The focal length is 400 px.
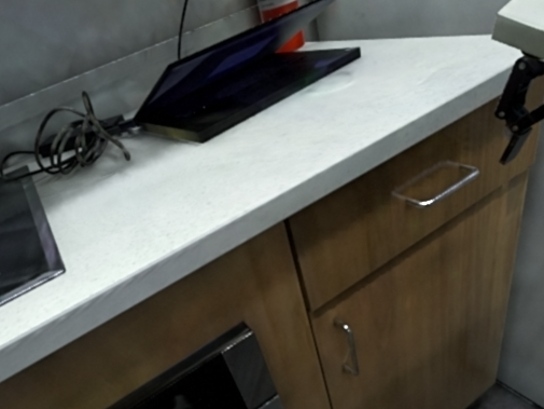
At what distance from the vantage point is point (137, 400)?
0.381 m

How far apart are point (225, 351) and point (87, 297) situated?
0.543 feet

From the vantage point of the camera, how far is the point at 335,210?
1.575 ft

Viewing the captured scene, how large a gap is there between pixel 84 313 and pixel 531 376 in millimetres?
1071

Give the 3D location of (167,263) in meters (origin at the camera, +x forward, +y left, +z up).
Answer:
(0.356, 0.099, -0.058)

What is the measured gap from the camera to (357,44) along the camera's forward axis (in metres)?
0.868

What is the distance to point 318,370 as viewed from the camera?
0.563 metres

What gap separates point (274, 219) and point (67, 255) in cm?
21.9

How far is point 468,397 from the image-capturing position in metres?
0.908

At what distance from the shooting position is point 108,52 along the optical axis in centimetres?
86.4

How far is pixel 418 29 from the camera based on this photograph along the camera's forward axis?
86.7 centimetres

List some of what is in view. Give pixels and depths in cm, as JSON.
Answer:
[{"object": "cupboard door", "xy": [412, 340], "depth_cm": 68.2}, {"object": "black laptop", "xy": [176, 107], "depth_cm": 74.8}]

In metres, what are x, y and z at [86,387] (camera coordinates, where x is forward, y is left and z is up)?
(0.363, 0.190, -0.188)

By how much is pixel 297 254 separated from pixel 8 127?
655 mm

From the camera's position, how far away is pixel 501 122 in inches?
23.97
